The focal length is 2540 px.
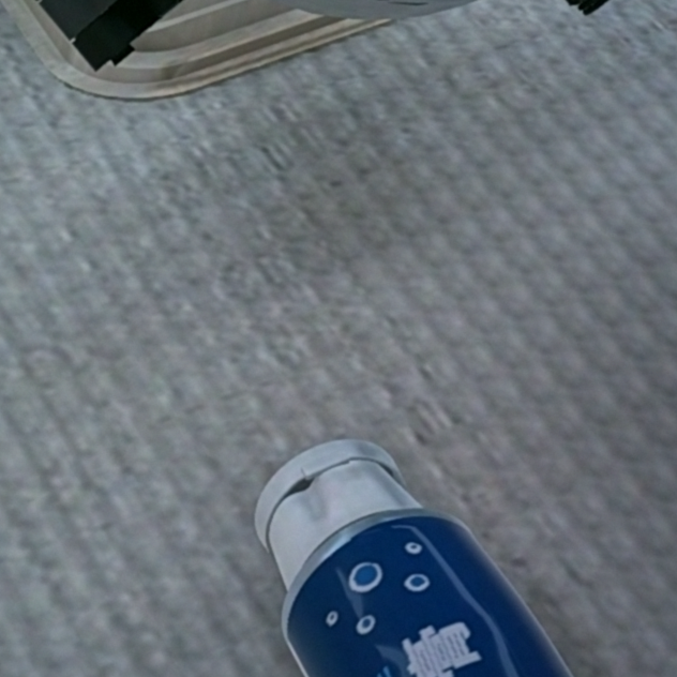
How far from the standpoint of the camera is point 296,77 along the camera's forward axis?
0.596 m

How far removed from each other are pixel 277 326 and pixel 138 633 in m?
0.086

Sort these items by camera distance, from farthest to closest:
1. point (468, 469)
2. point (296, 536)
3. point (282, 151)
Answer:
point (282, 151) → point (468, 469) → point (296, 536)

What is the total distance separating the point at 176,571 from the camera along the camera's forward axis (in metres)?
0.486

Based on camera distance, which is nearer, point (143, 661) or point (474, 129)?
point (143, 661)

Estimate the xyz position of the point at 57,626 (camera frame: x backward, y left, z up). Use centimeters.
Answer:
(-47.8, 5.3, -5.4)

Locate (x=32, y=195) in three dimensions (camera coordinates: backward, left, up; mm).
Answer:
(-571, 69, 32)

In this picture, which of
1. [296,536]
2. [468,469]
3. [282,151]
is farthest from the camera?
[282,151]

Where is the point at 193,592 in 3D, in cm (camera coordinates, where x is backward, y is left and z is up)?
(-48.2, 2.8, -4.8)

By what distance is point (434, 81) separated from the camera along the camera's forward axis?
1.939 ft

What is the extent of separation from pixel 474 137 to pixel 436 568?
168 mm

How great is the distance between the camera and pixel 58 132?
587 millimetres

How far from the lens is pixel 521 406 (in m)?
0.512

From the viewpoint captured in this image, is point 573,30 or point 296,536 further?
point 573,30

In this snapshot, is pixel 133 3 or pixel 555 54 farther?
pixel 555 54

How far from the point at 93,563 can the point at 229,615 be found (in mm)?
30

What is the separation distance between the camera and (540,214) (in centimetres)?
55.4

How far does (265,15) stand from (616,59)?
0.276ft

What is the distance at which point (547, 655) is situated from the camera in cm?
42.2

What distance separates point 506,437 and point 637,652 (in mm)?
60

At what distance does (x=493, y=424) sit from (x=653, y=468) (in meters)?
0.034

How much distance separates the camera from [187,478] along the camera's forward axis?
504mm

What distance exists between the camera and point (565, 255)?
1.785ft
